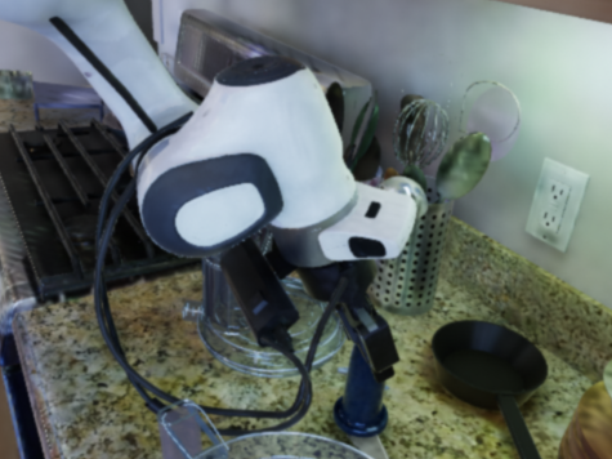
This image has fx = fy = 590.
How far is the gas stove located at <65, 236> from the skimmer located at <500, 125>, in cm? 67.1
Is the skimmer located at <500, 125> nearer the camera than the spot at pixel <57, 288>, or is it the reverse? skimmer located at <500, 125>
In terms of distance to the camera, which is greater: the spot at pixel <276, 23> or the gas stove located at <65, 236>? spot at pixel <276, 23>
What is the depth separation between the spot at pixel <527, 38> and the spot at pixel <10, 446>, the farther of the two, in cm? 91.0
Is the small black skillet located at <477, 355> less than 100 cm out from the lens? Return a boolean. true
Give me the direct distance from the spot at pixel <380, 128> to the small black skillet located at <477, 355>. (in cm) 46.9
